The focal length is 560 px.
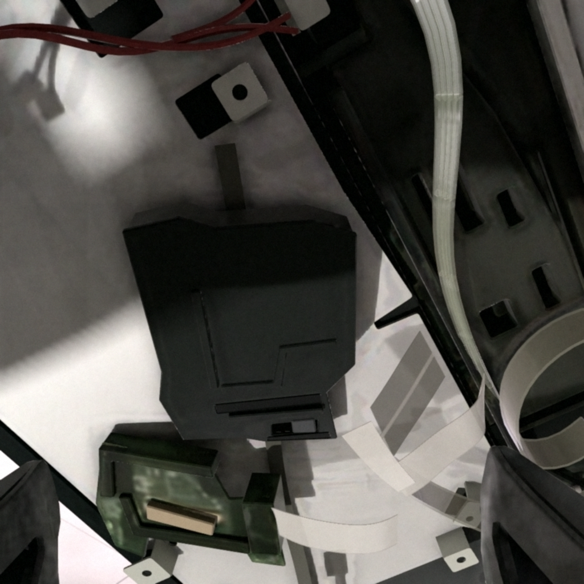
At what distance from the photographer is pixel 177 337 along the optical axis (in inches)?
5.83

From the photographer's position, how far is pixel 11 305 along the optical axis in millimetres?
160

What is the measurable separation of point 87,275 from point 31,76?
5.3 cm

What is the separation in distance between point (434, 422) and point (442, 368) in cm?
2.3

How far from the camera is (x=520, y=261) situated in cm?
15.9

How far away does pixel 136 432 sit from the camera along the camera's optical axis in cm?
18.4

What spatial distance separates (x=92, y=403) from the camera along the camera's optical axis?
0.583 feet

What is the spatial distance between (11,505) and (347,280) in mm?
86

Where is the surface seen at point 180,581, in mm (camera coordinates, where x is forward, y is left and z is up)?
(224, 45, -116)

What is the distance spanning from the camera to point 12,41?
128mm

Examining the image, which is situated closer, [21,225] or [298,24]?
[298,24]

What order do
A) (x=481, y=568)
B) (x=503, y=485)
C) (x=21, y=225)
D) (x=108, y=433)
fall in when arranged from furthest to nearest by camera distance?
(x=481, y=568) > (x=108, y=433) > (x=21, y=225) > (x=503, y=485)

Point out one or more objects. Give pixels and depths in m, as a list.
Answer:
- thin grey strip [234, 185]: 0.145 m
- small green circuit board [129, 480]: 0.182 m
- dark plastic cover [263, 276]: 0.137 m

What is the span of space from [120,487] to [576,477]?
168 millimetres

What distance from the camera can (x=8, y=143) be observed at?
0.138 meters

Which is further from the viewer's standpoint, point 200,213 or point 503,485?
point 200,213

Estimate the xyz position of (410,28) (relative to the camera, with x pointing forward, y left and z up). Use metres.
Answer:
(0.128, -0.027, 0.060)

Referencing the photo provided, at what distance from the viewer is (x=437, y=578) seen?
23.2 cm
